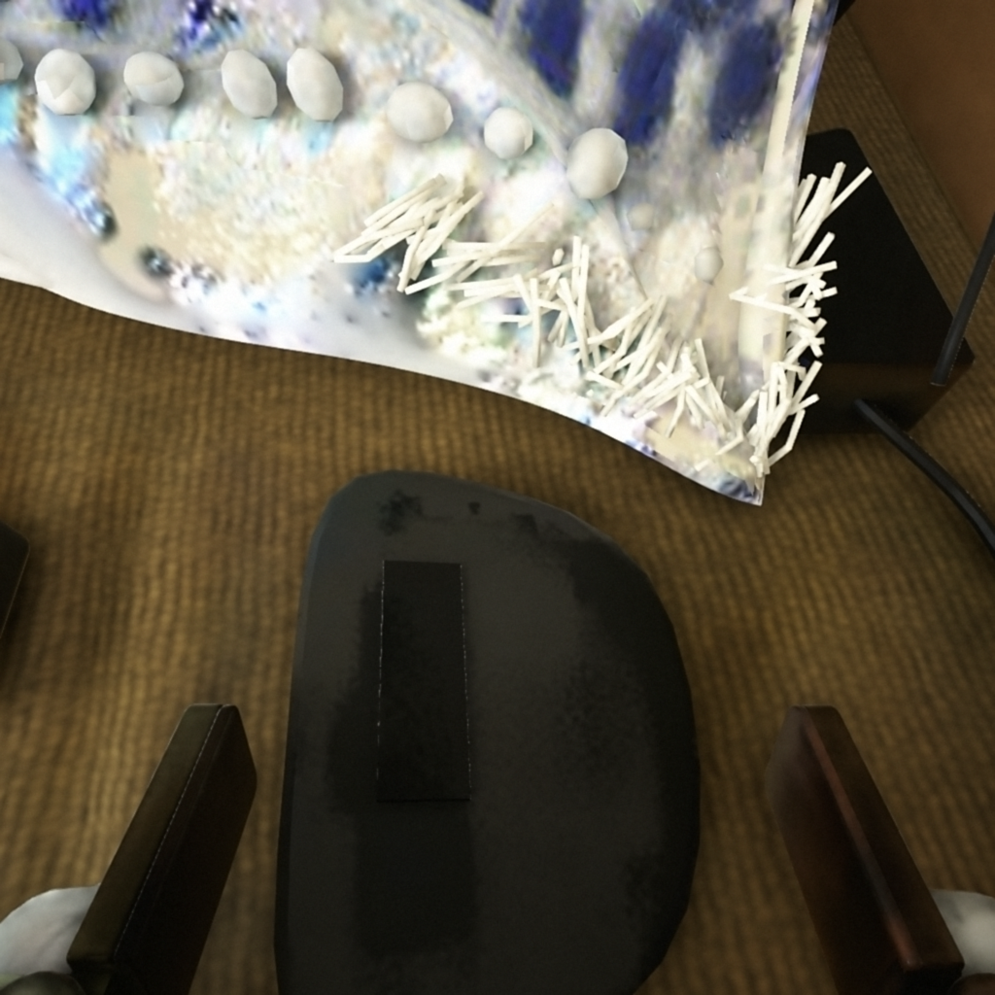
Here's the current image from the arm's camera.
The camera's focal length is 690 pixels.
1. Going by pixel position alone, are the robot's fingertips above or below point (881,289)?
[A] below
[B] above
A
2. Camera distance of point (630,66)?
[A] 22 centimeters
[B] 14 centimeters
B
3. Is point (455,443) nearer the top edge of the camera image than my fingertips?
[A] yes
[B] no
A
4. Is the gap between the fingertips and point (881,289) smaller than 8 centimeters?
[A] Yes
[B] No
B
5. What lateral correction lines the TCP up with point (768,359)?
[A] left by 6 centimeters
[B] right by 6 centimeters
B
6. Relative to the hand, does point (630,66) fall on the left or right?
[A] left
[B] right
B
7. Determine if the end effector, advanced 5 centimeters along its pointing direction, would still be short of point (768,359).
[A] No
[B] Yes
B
